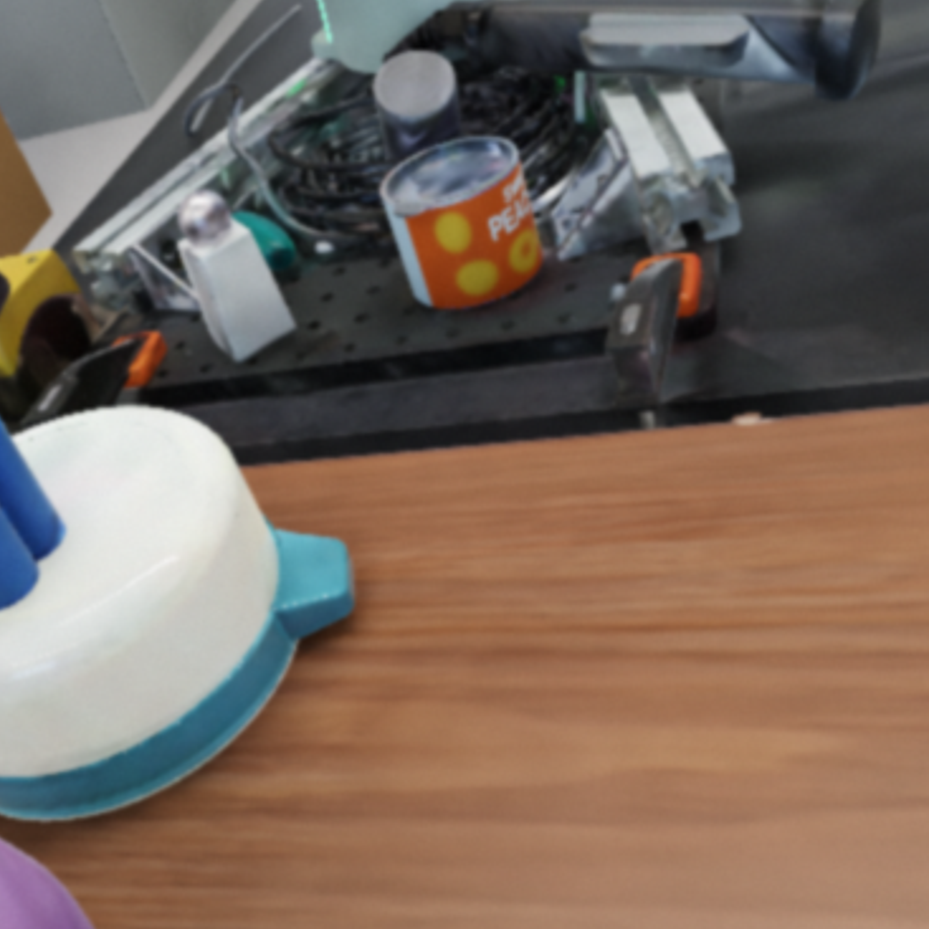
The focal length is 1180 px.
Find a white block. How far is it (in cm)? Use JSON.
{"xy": [234, 256], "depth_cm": 54.8}
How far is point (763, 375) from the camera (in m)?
0.46
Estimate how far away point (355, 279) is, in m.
0.60
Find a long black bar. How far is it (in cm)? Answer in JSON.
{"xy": [763, 44], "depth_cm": 53.8}
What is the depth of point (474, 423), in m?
0.50
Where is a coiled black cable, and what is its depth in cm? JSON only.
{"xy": [337, 155], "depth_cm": 67.3}
